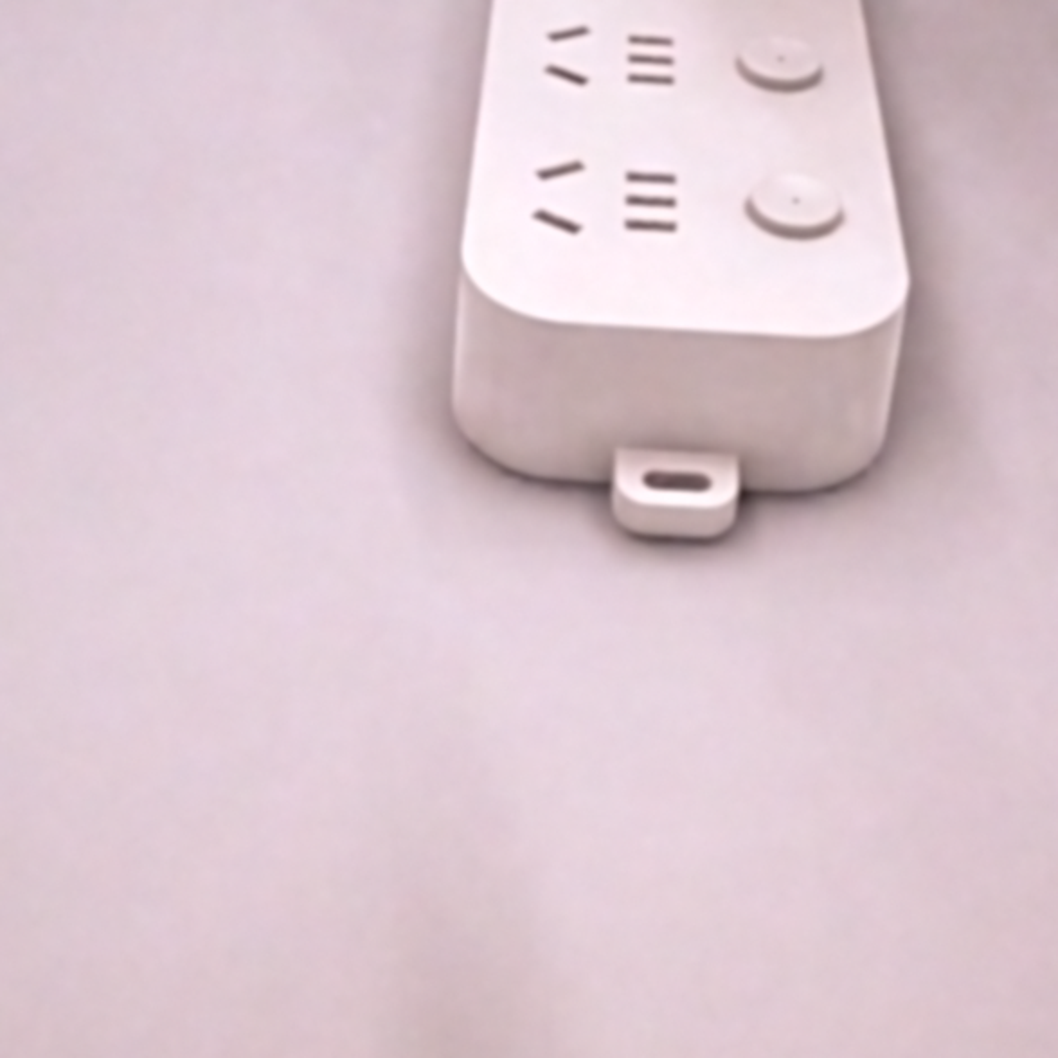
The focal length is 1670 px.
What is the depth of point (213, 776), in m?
0.22
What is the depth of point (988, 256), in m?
0.31
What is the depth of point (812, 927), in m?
0.21
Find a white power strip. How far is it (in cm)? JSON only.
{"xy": [659, 216], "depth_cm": 25.4}
